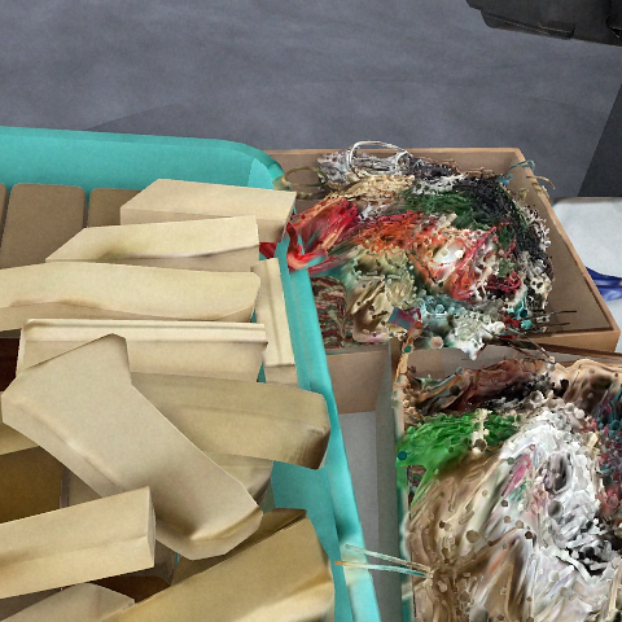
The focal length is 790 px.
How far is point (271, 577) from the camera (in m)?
0.33
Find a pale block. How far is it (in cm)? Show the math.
Location: (3, 552)
Edge pixels: (55, 510), (73, 584)
Apparent size = √((73 − 55)² + (584 − 510)²) = 76 px
Real size ≈ 2.7 cm
Distance = focal length × real size / apparent size = 790 × 2.7 / 76 = 28.1 cm
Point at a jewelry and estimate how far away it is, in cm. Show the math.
Location: (568, 547)
Edge pixels: (564, 449), (613, 608)
Apparent size = √((613 − 564)² + (608 − 449)²) = 166 px
Real size ≈ 8.7 cm
Distance = focal length × real size / apparent size = 790 × 8.7 / 166 = 41.4 cm
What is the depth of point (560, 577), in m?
0.40
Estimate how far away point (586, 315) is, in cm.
56.0
